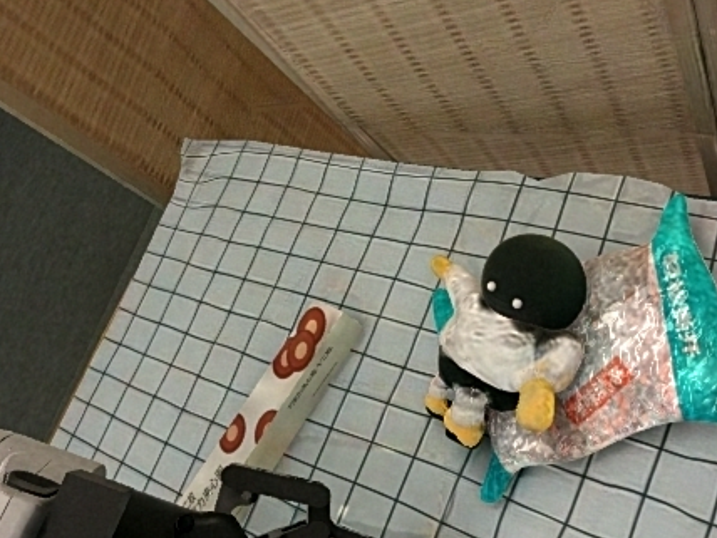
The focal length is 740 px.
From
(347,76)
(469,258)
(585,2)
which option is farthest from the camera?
(347,76)

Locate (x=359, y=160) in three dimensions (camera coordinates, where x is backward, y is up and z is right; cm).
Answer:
(-78.2, 11.2, 0.3)

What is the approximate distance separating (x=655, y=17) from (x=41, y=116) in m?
0.757

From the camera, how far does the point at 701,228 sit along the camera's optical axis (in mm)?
551

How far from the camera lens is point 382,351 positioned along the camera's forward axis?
0.668 m

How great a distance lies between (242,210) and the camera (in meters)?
0.848

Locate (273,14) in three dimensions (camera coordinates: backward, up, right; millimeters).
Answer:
(-825, 271, -88)

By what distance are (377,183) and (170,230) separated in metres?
0.286

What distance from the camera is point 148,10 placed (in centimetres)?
115.0

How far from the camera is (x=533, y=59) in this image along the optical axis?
0.793m

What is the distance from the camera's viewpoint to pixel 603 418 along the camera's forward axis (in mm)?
490

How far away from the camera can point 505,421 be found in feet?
1.763

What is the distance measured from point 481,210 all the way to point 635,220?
141 mm

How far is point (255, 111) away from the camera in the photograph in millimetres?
1322

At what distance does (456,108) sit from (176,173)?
0.494m

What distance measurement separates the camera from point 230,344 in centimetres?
77.4

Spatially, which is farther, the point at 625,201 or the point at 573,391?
the point at 625,201

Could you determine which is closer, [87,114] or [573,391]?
[573,391]

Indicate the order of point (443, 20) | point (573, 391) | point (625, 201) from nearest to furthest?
1. point (573, 391)
2. point (625, 201)
3. point (443, 20)

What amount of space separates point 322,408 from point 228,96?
747 mm

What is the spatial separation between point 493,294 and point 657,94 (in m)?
0.441

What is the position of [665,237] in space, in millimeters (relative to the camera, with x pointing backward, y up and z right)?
(-509, 23, 219)

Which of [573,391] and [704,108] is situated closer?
[573,391]
